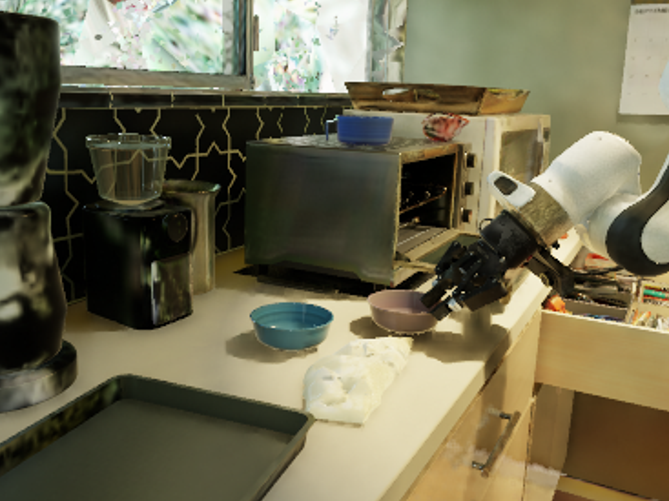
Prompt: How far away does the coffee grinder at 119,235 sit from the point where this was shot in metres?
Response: 0.955 metres

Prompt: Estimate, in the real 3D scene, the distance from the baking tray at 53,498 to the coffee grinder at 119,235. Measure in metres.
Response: 0.451 metres

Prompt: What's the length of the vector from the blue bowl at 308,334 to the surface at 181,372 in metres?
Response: 0.172 metres

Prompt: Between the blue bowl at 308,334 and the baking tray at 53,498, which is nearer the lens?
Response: The baking tray

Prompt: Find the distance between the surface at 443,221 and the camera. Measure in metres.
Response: 1.422 metres

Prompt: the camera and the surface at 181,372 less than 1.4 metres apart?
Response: Yes

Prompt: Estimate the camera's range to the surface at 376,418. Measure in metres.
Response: 0.743 metres

